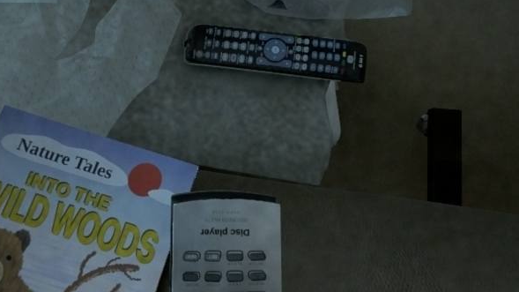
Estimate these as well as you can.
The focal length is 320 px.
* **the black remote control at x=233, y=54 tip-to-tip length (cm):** 20.7
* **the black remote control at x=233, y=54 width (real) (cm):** 4.8
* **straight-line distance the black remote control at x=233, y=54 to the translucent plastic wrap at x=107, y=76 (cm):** 15.1
